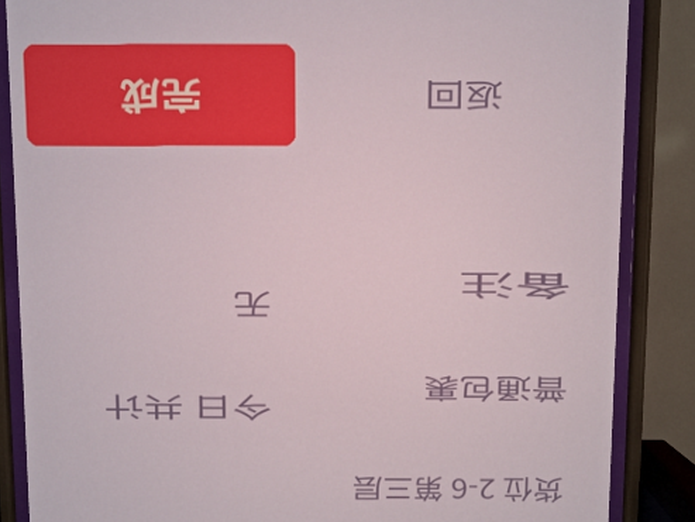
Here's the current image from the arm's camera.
**distance from camera to the spot at pixel [97, 105]? Tell me briefly.**
Maybe 10.3 cm.

**Estimate depth: the spot at pixel [28, 251]. Tell me briefly.**
Looks like 10.6 cm.

**What depth does the camera see the spot at pixel [654, 112] at? Answer in a sentence.**
The camera is 10.2 cm from the spot at pixel [654, 112].

